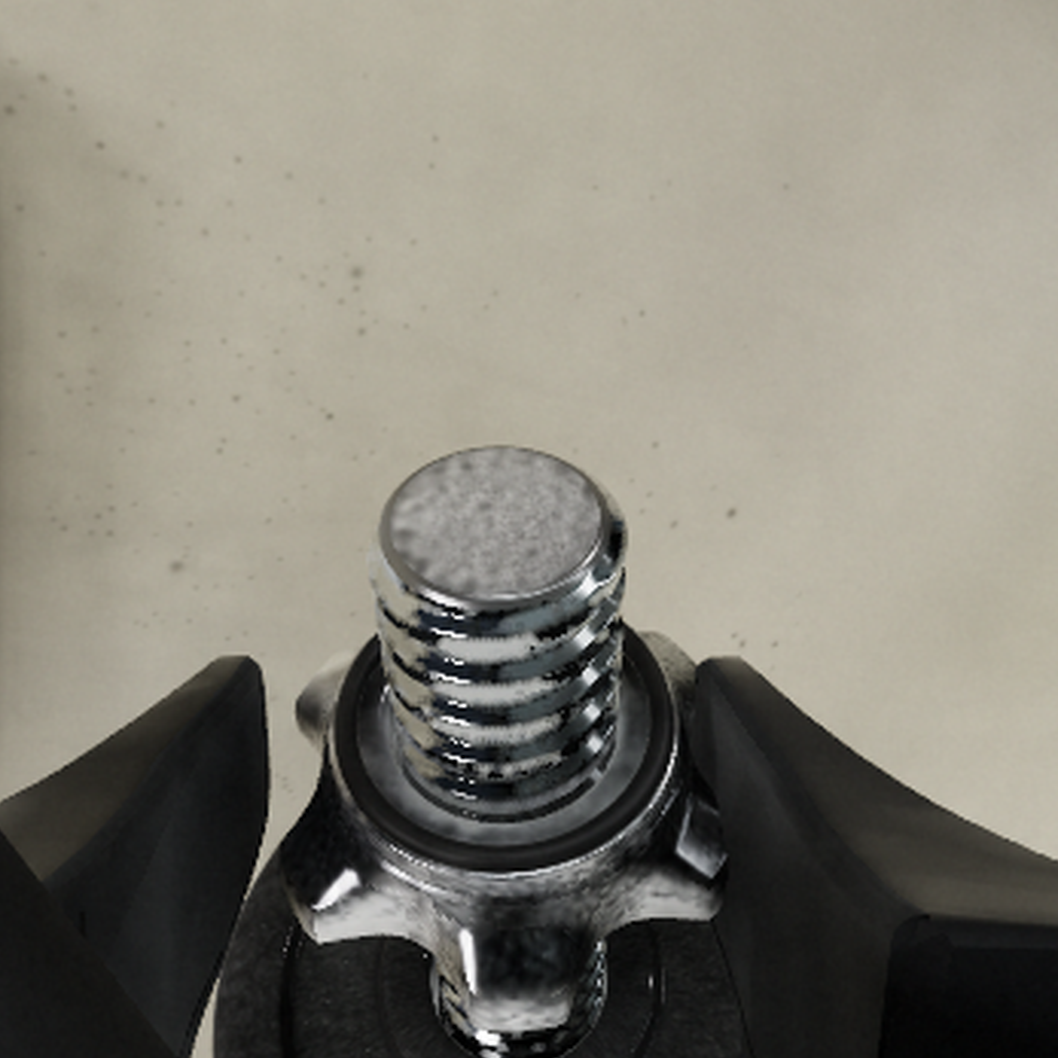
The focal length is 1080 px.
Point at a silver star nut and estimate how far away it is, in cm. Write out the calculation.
Pixel: (507, 946)
Endpoints: (284, 839), (719, 817)
Size in pixels = √((719 − 284)² + (839 − 817)²) = 436 px
Actual size ≈ 4.7 cm
Distance = focal length × actual size ÷ size in pixels = 1080 × 4.7 ÷ 436 = 11.6 cm
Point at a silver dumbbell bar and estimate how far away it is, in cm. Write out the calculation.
Pixel: (516, 718)
Endpoints: (378, 634), (621, 634)
Size in pixels = 621 − 378 = 243 px
Actual size ≈ 2.4 cm
Distance = focal length × actual size ÷ size in pixels = 1080 × 2.4 ÷ 243 = 10.7 cm
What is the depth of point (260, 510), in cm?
25.8
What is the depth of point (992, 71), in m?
0.307
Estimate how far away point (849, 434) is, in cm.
34.4
